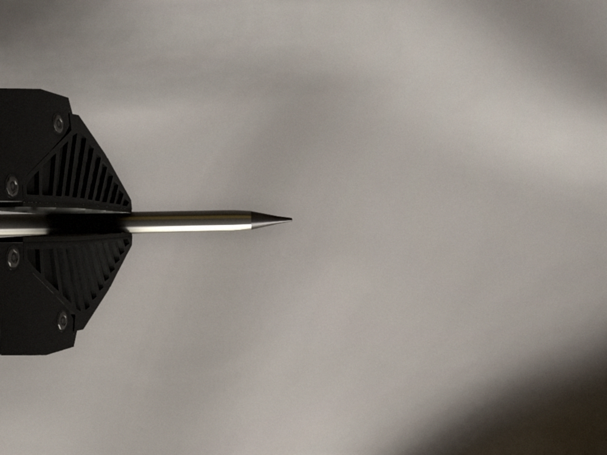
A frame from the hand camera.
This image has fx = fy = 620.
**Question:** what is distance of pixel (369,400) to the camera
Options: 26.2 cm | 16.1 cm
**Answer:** 26.2 cm

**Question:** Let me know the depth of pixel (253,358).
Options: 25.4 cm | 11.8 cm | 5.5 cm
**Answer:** 25.4 cm

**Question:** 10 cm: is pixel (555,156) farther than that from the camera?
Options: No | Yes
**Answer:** Yes

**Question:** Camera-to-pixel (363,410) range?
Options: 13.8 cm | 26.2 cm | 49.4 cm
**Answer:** 26.2 cm

